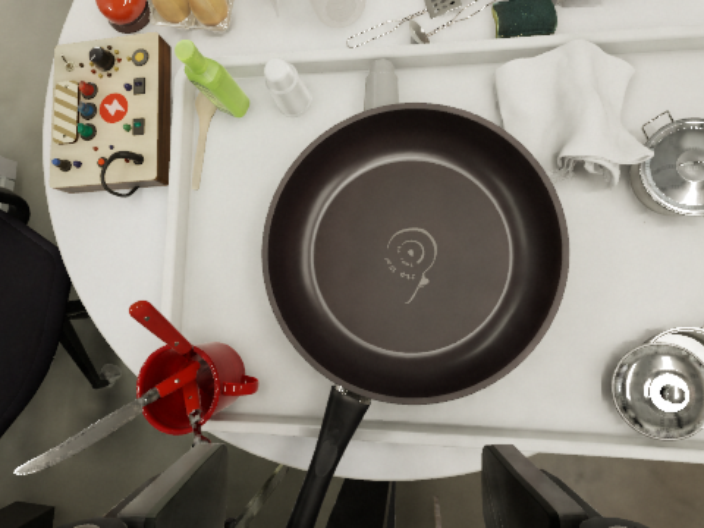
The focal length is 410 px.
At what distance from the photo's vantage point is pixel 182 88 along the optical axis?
517 millimetres

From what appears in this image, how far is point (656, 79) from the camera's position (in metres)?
0.456

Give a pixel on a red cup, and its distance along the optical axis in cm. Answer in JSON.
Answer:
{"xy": [228, 387], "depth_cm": 43.2}

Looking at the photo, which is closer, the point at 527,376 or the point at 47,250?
the point at 527,376

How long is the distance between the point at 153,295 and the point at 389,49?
1.367ft

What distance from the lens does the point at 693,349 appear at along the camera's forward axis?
0.424m

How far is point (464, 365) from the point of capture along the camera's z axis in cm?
44.1

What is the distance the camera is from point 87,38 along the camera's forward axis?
0.582 m

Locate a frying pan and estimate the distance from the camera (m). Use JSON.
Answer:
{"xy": [420, 283], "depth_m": 0.469}

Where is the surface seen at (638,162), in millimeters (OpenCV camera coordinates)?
(283, -100, 404)

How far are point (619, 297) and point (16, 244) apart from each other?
1084mm

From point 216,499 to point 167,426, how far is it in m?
0.383

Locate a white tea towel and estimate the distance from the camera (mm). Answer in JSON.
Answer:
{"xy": [552, 96], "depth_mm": 446}

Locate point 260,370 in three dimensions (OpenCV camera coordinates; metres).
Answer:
(-0.108, 0.126, 0.493)

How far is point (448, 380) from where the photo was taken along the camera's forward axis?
43.0 centimetres

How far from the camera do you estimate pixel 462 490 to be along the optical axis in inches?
44.42

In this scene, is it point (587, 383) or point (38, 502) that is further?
point (38, 502)

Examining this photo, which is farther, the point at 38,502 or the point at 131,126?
the point at 38,502

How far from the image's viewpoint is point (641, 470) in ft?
3.502
